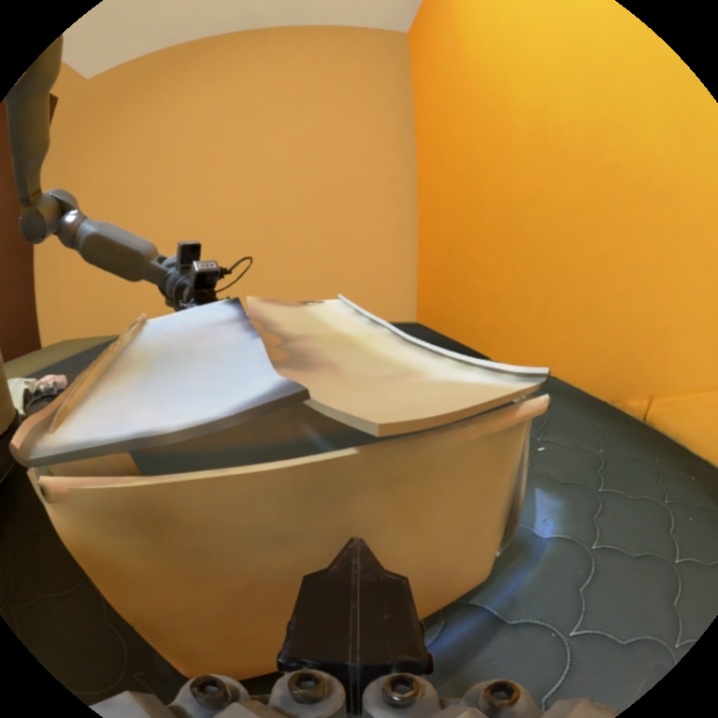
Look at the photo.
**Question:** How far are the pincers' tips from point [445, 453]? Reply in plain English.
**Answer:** Distance from the fingertips to point [445, 453]: 47mm.

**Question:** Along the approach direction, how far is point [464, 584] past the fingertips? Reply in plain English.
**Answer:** Ignoring sideways offset, point [464, 584] is ahead of the fingertips along the gripper's pointing direction by 69mm.

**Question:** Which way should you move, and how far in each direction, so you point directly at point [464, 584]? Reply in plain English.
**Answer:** Relative to where the gripper currently aims, point [464, 584] lies 70mm to the right and 82mm down.

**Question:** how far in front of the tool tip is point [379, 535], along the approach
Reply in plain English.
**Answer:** To be level with point [379, 535], the gripper must still advance 12mm.

